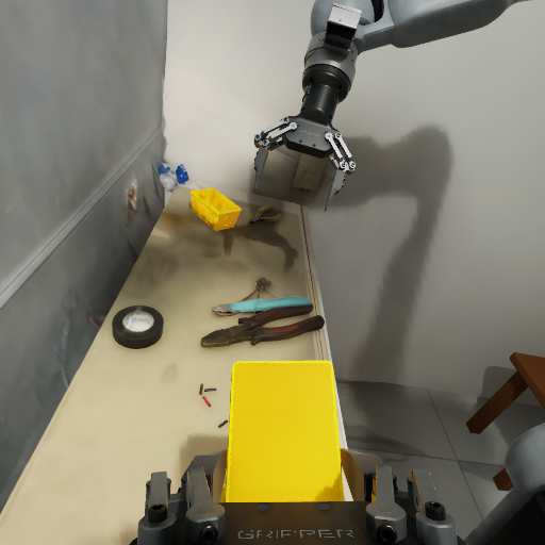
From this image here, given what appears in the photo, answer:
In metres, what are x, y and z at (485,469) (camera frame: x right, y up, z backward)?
(0.861, -0.796, -1.465)

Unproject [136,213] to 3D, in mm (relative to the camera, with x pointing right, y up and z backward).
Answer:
(-281, 122, -752)

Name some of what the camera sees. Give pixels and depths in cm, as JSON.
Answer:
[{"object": "large dark red handled pliers", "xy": [252, 329], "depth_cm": 56.0}, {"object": "yellow junction box", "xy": [221, 214], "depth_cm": 75.7}, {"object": "black tape roll", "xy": [134, 328], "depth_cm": 51.1}]

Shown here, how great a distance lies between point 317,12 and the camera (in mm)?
526

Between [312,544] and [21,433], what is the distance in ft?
1.512

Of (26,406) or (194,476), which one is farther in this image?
(26,406)

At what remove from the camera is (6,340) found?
371 mm

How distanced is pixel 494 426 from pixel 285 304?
158.9 cm

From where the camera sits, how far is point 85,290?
55.1 cm

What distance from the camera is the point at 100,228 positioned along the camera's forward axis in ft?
1.904

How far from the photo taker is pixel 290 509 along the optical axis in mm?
118

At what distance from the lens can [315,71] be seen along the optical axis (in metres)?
0.508

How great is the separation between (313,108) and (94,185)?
34.1 cm

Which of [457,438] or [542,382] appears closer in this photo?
[542,382]

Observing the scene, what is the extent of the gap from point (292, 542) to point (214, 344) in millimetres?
424

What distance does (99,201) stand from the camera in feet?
1.847

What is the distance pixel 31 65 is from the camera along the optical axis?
0.344m

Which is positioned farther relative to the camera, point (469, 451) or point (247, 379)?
point (469, 451)
